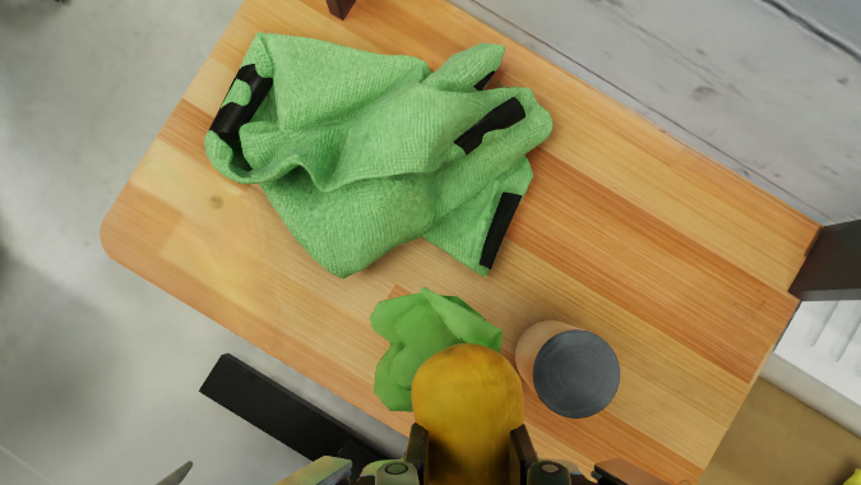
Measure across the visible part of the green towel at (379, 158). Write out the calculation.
Real span ~ 18.6 cm
Edge pixels: (205, 150), (530, 165)
Apparent span = sqrt((530 - 205)**2 + (165 - 150)**2) = 325 px
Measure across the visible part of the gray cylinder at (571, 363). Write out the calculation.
Real span ~ 4.3 cm
Edge pixels: (535, 393), (602, 338)
Apparent span = sqrt((602 - 535)**2 + (393 - 338)**2) = 87 px
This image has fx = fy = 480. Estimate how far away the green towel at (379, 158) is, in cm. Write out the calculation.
Distance from the camera = focal length * real span / apparent span = 480 * 18.6 / 325 = 27.5 cm
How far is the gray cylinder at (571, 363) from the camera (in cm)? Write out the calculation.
Distance from the camera = focal length * real span / apparent span = 480 * 4.3 / 87 = 23.7 cm
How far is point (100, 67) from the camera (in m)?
0.874
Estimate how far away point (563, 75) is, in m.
0.305
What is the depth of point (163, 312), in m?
0.858
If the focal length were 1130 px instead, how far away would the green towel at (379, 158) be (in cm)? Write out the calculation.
Distance from the camera = focal length * real span / apparent span = 1130 * 18.6 / 325 = 64.7 cm
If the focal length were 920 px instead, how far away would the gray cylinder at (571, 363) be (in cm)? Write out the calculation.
Distance from the camera = focal length * real span / apparent span = 920 * 4.3 / 87 = 45.5 cm
